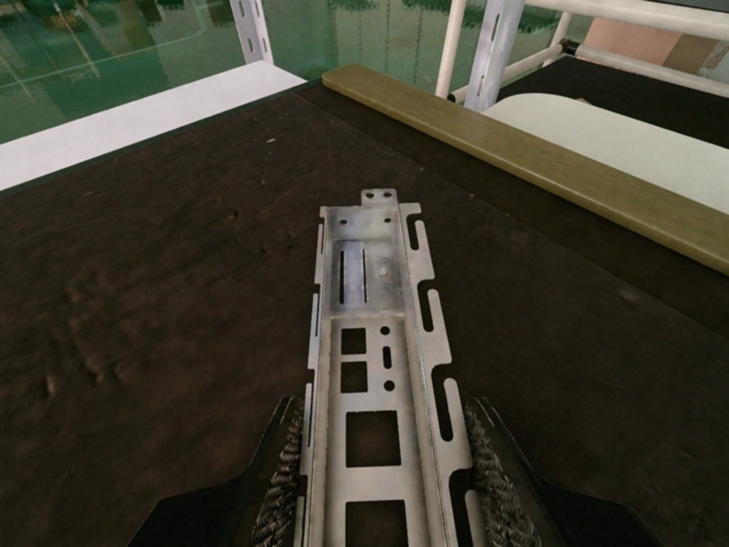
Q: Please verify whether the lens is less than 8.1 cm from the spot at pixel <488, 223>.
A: No
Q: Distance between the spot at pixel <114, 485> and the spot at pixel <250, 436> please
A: Around 3.8 cm, point to point.
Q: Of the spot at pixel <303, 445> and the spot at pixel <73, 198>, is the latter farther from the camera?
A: Yes
